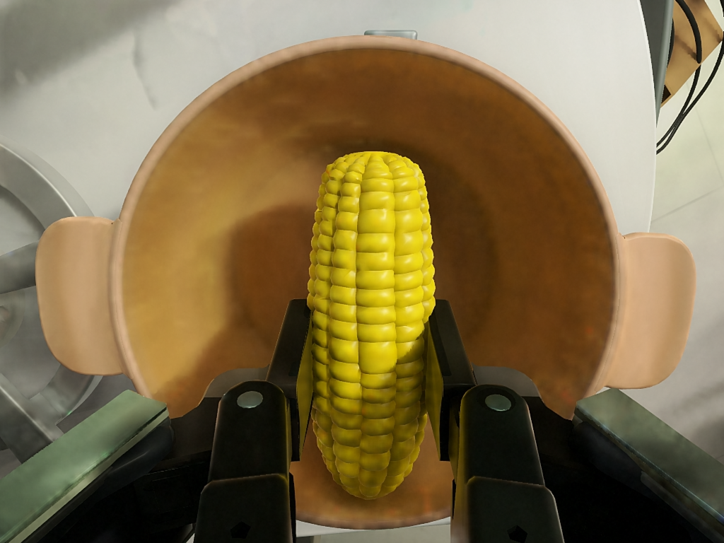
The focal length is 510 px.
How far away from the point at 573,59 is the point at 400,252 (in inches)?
4.75

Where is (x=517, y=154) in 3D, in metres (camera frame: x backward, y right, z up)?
(-0.135, 0.041, 0.031)

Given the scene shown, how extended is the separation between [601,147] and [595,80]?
0.02m

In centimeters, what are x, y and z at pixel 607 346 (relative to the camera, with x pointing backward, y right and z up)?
(-12.2, 5.8, -1.8)

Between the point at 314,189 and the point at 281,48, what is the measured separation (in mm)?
61

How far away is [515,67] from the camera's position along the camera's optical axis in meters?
0.18

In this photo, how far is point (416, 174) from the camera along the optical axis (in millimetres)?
116

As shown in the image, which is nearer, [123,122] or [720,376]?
[123,122]

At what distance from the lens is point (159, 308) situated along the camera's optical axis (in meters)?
0.14

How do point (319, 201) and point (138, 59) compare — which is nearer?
point (319, 201)

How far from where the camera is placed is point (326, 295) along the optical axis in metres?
0.12

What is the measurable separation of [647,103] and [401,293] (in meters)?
0.14

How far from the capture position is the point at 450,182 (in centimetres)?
15.9

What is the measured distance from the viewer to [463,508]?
7.2 cm

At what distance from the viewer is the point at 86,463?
0.248 ft

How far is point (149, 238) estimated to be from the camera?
128mm

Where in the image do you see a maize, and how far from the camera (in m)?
(386,211), 0.111 m
